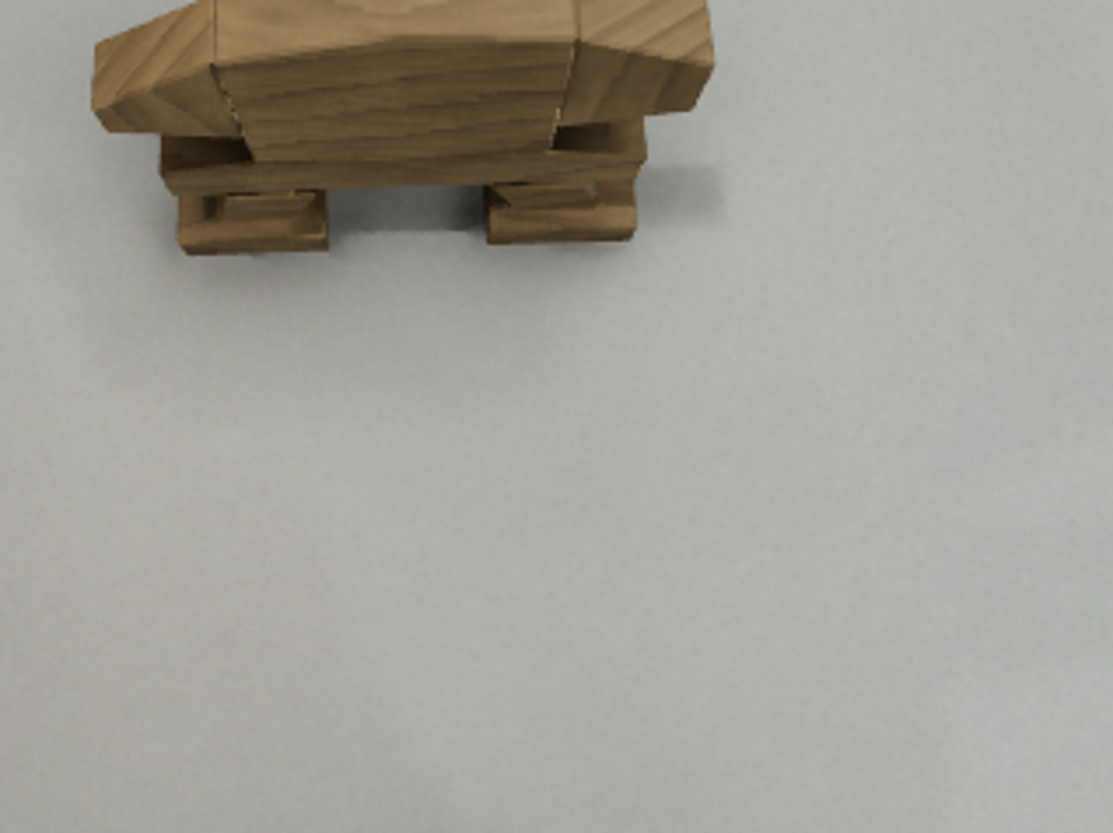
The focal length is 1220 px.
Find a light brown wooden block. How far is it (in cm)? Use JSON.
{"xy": [271, 75], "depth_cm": 8.7}
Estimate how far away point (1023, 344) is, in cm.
12.2
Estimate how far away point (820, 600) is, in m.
0.12
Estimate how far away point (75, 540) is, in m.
0.12
